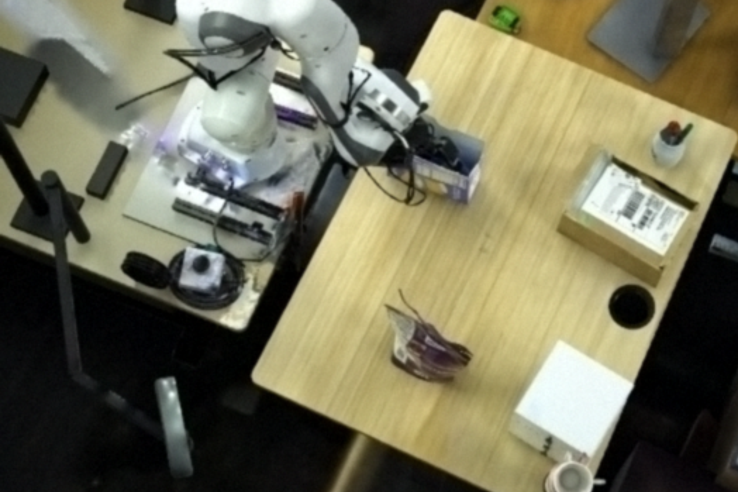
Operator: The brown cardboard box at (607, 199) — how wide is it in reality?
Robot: Roughly 0.25 m.
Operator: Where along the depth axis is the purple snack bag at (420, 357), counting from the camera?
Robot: Roughly 3.05 m.
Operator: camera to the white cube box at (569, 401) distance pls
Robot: Roughly 2.97 m.
